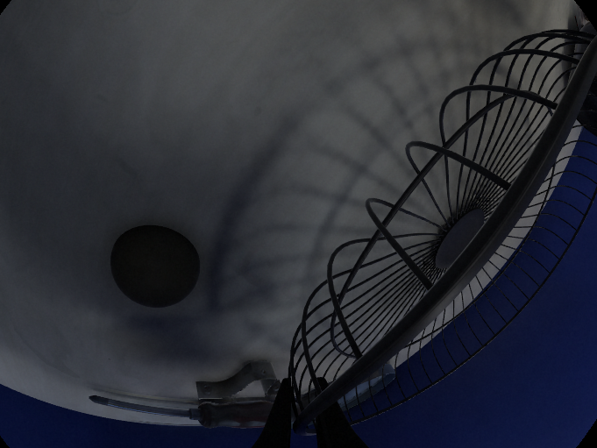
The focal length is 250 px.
Q1. How far away does the bent metal bracket seen at 224,390 sit from the point where this was shot?
A1. 153 mm

Q2. Under 20 mm from the camera, the spot at 118,40? Yes or no?
A2. no

Q3. Is the spot at 241,439 further back in the scene than the spot at 192,138? Yes or no?
A3. yes

Q4. What's the spatial distance between the bent metal bracket seen at 224,390 and the spot at 192,138?
A4. 177 mm

Q5. How far from the camera would you say the spot at 181,372 is?
A5. 138 mm

Q6. How far away does the spot at 230,168 sit from the point where this was shot?
A6. 78 mm

Q7. Under 200 mm from the camera, the spot at 161,161? Yes or no?
A7. yes

Q8. Where along the depth axis is the spot at 304,112, counting from the camera?
A8. 75 mm

